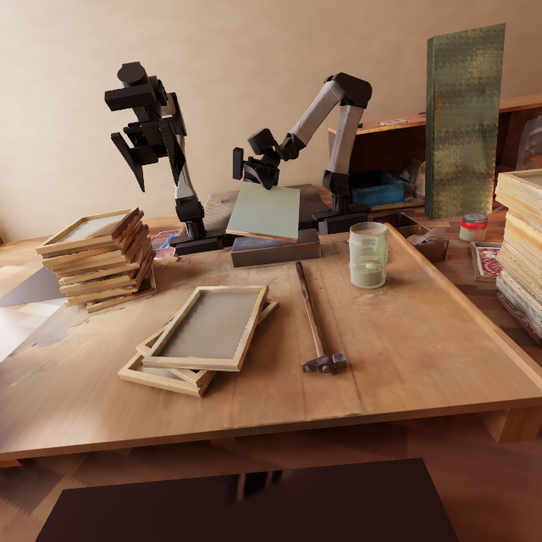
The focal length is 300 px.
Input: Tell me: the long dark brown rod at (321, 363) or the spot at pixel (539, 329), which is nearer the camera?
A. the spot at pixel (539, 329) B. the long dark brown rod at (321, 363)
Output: B.
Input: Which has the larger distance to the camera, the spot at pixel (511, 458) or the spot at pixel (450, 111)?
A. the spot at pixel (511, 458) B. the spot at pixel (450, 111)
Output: B.
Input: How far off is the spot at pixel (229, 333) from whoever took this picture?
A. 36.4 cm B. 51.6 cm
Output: B.
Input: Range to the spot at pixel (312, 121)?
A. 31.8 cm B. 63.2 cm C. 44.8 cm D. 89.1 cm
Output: D.
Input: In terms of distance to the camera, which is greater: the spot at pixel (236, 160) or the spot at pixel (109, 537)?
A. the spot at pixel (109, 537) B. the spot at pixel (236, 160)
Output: B.
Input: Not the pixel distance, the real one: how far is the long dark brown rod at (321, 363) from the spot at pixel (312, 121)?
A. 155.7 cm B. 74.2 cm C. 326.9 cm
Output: B.
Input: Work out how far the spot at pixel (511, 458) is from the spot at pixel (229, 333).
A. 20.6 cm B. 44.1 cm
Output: B.
